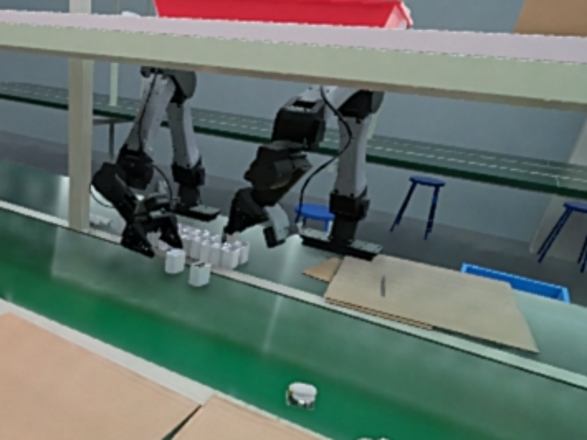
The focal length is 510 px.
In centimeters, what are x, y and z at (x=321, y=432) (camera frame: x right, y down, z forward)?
(3.0, 28.6, 65.9)

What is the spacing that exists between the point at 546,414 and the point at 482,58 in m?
0.56

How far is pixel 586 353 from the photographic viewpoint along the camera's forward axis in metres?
1.08

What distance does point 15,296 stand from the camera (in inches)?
32.91

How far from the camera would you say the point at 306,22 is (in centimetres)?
73.0

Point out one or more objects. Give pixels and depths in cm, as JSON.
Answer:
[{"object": "large beige sheet", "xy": [425, 298], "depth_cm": 118.5}]

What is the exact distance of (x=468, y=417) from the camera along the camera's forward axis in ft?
2.55

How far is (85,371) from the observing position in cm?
65.0

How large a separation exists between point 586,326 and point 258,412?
828mm

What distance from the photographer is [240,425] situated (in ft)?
2.02

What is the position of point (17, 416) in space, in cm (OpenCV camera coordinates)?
(-33.7, 23.8, 52.7)

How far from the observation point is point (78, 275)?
0.98 m

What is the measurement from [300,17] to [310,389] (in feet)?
1.58

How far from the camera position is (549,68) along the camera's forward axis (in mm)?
531
